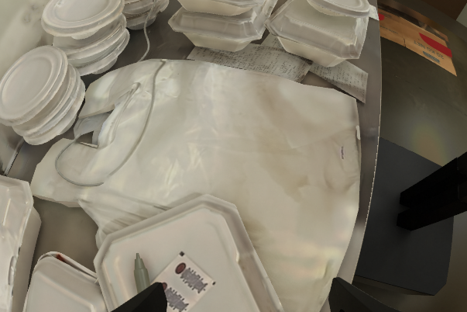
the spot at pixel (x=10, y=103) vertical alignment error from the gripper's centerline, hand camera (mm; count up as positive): +106
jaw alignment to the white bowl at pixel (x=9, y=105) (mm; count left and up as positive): +324, +103
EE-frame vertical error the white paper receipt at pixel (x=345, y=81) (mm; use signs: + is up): +116
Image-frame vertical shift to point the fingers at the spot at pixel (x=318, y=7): up
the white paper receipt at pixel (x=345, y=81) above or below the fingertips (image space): above
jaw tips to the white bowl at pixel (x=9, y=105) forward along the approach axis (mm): 171
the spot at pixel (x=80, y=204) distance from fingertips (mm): 262
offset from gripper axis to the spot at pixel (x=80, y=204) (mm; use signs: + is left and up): +203, -36
